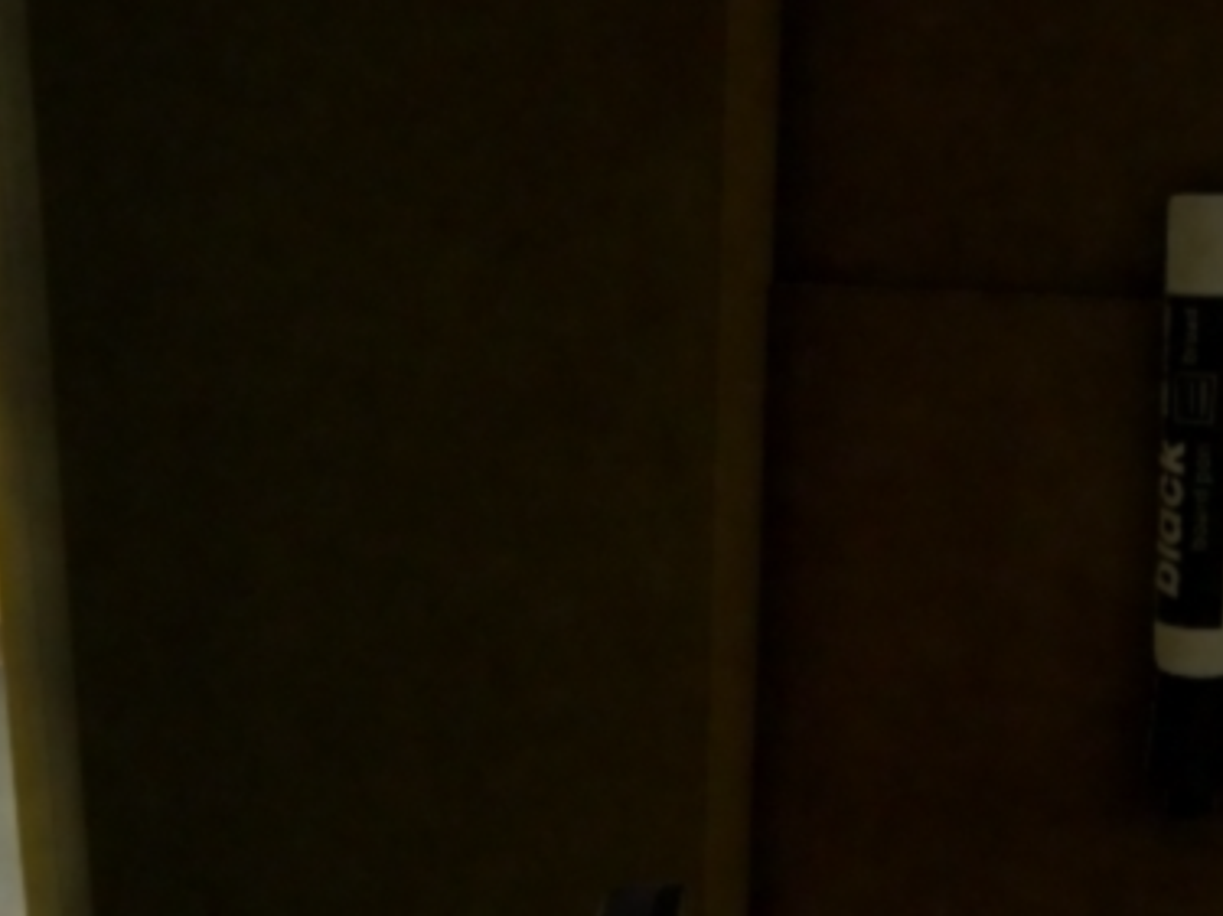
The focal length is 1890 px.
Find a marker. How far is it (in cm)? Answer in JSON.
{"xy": [1214, 396], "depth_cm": 35.4}
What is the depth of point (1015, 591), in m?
0.389
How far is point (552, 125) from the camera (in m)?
0.229
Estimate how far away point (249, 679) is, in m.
0.175
